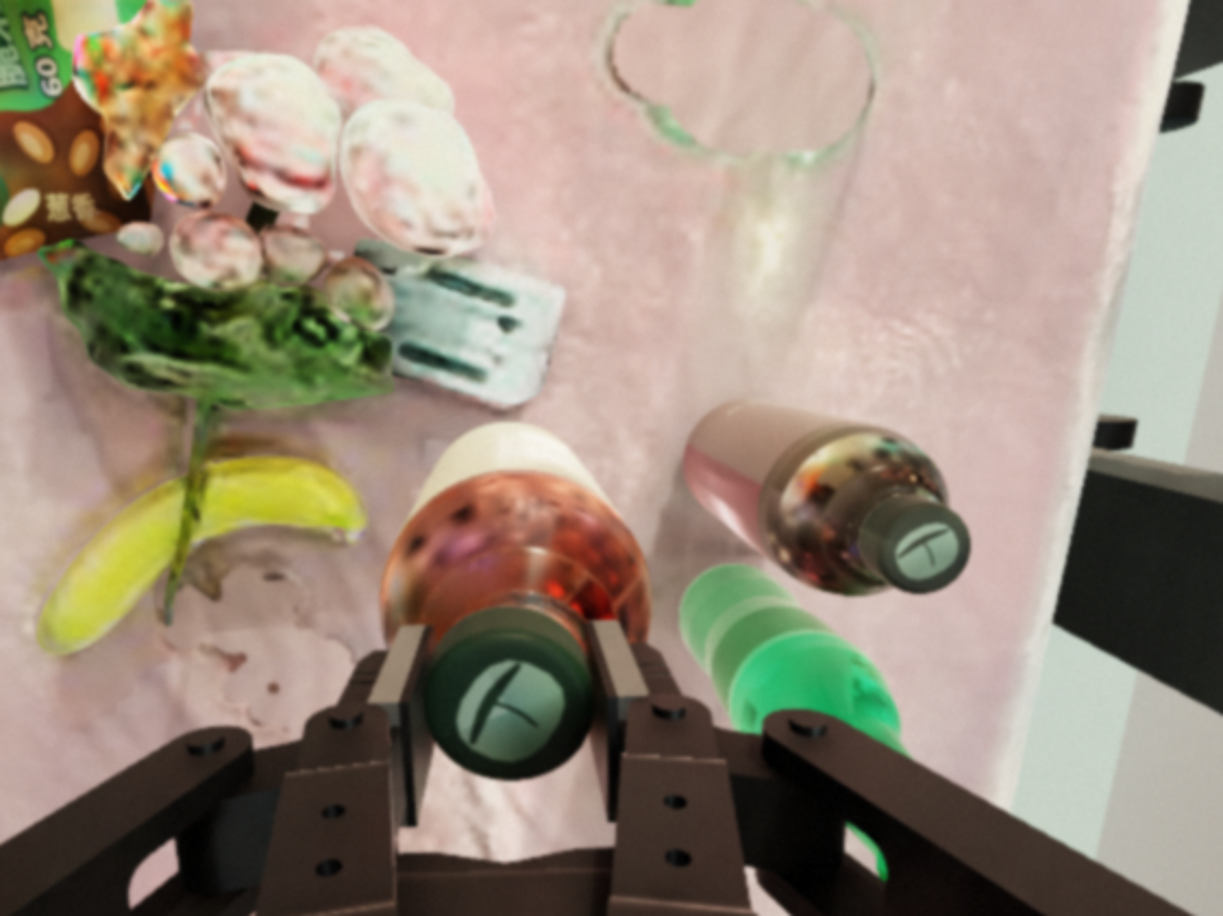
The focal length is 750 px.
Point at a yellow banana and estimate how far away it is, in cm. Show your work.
Position in the image: (88, 595)
Opposite edges: (91, 539), (146, 591)
Apparent span = √((146 - 91)² + (591 - 539)²) = 76 px
Physical span ≈ 3.7 cm
Distance = focal length × physical span / apparent span = 750 × 3.7 / 76 = 36.5 cm
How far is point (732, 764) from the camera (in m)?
0.104
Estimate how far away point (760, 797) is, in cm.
10.1
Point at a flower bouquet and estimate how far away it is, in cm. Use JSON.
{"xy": [338, 357], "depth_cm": 35.3}
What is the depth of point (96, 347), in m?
0.357
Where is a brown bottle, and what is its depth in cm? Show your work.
Position in the image: (797, 477)
Opposite edges: (761, 553), (855, 420)
Apparent span = √((855 - 761)² + (553 - 420)²) = 163 px
Physical span ≈ 5.9 cm
Distance = focal length × physical span / apparent span = 750 × 5.9 / 163 = 27.1 cm
